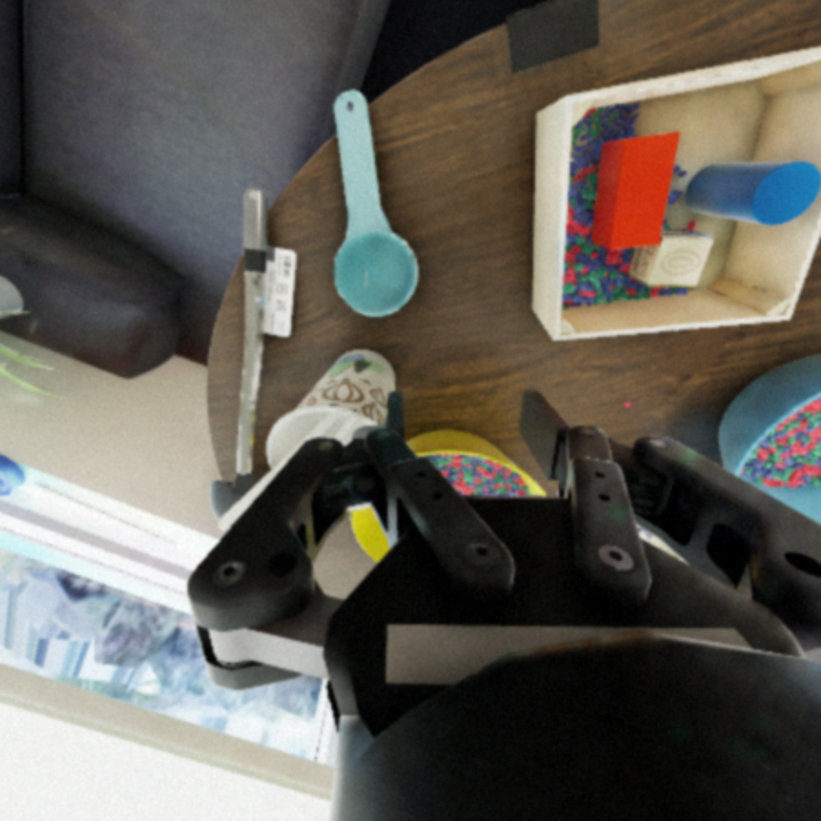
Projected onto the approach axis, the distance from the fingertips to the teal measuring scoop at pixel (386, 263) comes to 13.9 cm.
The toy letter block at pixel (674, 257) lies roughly 17.4 cm from the fingertips.
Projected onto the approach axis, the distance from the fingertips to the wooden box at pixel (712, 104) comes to 10.5 cm.
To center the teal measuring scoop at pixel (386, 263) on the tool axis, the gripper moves 3.9 cm left and 5.4 cm up.
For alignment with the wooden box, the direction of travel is right.
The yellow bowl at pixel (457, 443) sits 14.1 cm from the gripper's fingertips.
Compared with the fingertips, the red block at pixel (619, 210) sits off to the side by 10.1 cm right.
